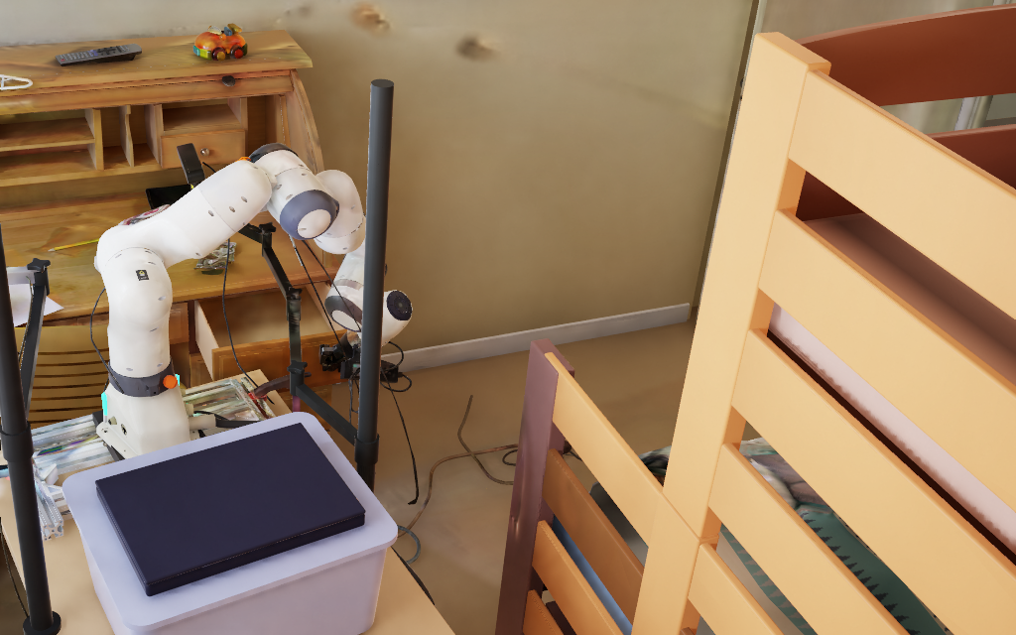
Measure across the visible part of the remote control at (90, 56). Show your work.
Real size: about 19.4 cm
Endpoints: (57, 61), (141, 50)
Apparent size = sqrt((141 - 57)^2 + (61 - 50)^2) = 85 px
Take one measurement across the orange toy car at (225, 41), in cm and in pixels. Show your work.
Real size: about 12.6 cm
Endpoints: (193, 46), (244, 39)
Apparent size = sqrt((244 - 193)^2 + (46 - 39)^2) = 51 px
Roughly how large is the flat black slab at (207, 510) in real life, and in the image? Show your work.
Real size: about 36.2 cm
Endpoints: (119, 540), (334, 468)
Apparent size = sqrt((334 - 119)^2 + (540 - 468)^2) = 227 px
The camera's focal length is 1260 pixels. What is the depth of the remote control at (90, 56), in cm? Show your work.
Depth = focal length * real size / apparent size = 1260 * 19.4 / 85 = 287.6 cm
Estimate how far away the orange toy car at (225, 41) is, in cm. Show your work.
Depth = focal length * real size / apparent size = 1260 * 12.6 / 51 = 311.3 cm
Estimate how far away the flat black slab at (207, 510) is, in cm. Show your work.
Depth = focal length * real size / apparent size = 1260 * 36.2 / 227 = 200.9 cm
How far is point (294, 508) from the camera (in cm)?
201.9
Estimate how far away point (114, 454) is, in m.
2.399
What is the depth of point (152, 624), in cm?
183.8
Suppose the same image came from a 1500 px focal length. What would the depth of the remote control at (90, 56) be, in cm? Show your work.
Depth = focal length * real size / apparent size = 1500 * 19.4 / 85 = 342.4 cm
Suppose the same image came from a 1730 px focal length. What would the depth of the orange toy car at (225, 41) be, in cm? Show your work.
Depth = focal length * real size / apparent size = 1730 * 12.6 / 51 = 427.4 cm
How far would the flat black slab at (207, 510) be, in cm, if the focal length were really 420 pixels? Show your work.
Depth = focal length * real size / apparent size = 420 * 36.2 / 227 = 67.0 cm
